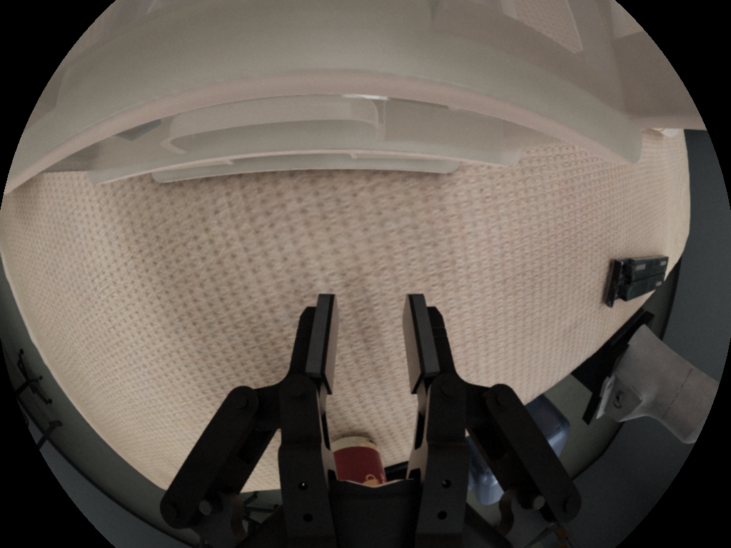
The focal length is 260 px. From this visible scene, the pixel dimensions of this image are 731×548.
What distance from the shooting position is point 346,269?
171mm

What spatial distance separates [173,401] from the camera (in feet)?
0.614

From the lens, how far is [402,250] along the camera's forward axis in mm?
173

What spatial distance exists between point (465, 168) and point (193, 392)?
0.301 m

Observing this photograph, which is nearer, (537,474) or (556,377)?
(537,474)

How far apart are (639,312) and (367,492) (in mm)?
578

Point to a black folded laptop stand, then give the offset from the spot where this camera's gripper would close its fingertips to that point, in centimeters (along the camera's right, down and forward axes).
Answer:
(634,281), offset (37.7, -0.8, 10.8)

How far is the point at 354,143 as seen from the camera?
0.084 meters

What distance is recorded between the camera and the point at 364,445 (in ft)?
0.690

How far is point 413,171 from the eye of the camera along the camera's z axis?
0.157 meters

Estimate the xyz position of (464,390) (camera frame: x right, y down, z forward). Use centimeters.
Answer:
(3.2, 3.7, 7.2)

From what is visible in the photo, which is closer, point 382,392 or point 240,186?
point 240,186

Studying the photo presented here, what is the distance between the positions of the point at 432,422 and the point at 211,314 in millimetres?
171

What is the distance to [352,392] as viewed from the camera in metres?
0.207

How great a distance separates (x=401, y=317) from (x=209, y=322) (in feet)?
0.487

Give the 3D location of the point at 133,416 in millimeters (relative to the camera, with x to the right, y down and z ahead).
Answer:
(-288, 177, 188)

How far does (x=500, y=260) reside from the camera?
0.616 feet
